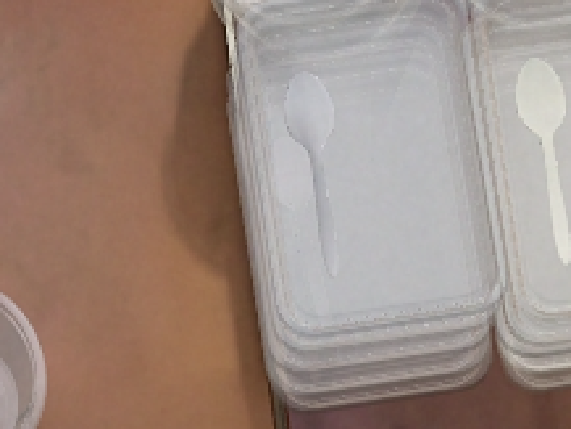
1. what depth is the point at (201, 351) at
276cm
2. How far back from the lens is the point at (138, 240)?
278cm
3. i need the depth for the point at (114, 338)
277cm
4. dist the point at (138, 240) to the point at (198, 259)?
3cm
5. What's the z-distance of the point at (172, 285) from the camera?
277cm
